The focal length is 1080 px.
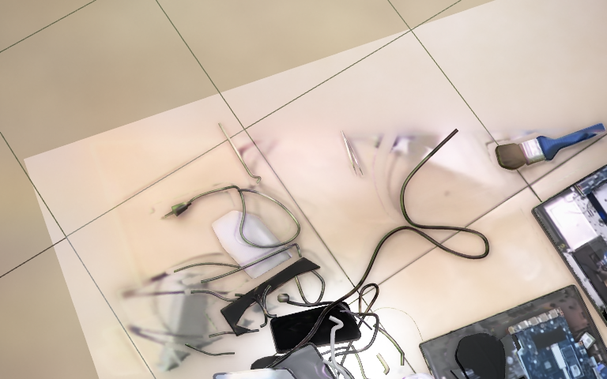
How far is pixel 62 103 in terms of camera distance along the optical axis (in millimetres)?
2068

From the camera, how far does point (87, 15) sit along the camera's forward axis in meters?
2.133

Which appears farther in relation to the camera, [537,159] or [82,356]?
[537,159]

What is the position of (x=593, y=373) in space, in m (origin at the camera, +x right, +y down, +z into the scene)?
(0.523, 0.332, 1.951)

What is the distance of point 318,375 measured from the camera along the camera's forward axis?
1.859 m

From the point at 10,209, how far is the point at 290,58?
60.8cm

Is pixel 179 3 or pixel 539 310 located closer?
pixel 539 310

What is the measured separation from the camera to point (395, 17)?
2178 mm

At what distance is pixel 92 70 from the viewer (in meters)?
2.095

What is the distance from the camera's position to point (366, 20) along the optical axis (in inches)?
85.52

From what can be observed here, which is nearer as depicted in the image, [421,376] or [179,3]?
[421,376]

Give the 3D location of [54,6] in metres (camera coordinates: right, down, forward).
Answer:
(-0.490, -0.361, 2.135)

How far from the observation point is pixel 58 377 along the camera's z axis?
1.899m

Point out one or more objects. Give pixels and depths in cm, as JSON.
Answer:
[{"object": "white paper", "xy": [224, 229], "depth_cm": 200.3}, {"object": "paint brush", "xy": [544, 148], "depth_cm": 209.4}, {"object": "blue motherboard", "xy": [566, 358], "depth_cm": 195.3}]

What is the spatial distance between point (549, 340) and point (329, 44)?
0.712 metres

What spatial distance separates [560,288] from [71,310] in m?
0.894

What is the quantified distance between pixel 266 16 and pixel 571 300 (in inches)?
31.80

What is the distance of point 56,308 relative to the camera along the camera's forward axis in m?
1.938
